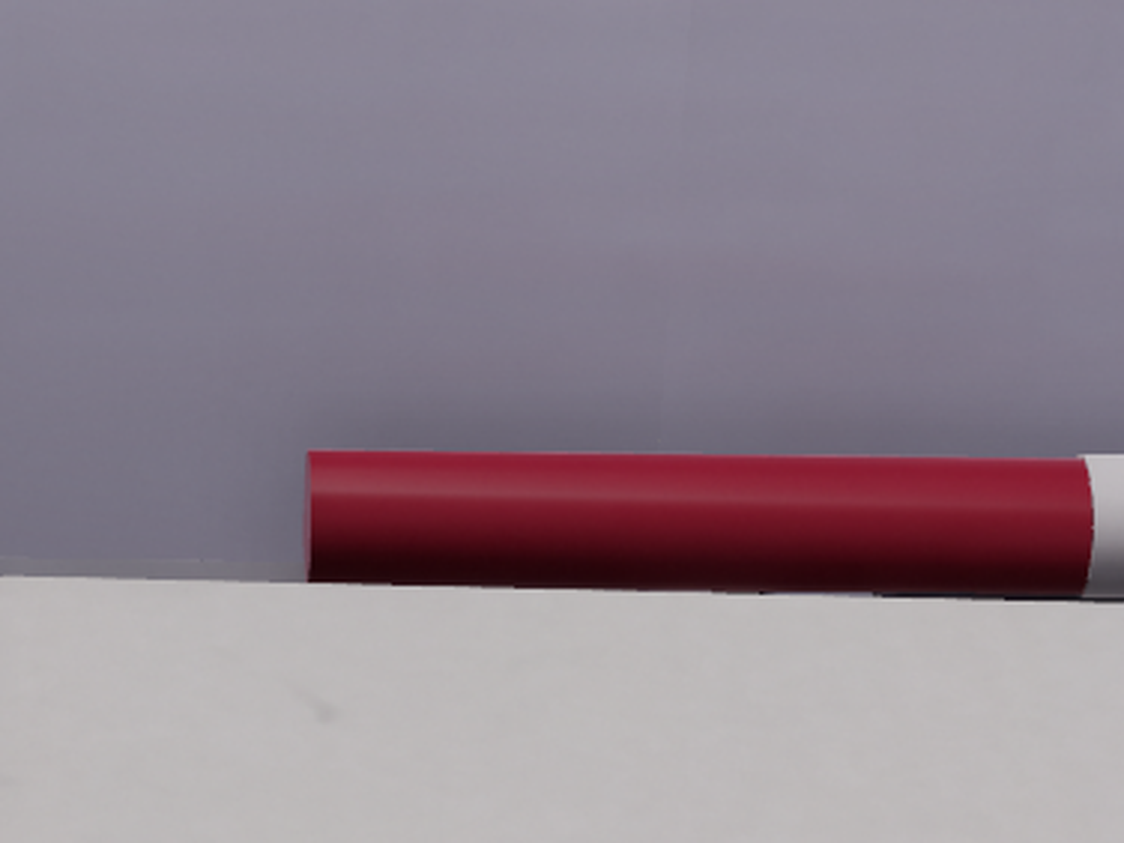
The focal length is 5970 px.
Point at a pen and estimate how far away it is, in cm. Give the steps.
Location: (461, 533)
Edges: (877, 457), (877, 591)
Apparent size = 591 - 457 = 134 px
Real size ~ 1.1 cm
Distance = focal length * real size / apparent size = 5970 * 1.1 / 134 = 49.0 cm
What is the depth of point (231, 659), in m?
0.43
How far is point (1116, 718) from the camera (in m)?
0.44
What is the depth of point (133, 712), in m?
0.43
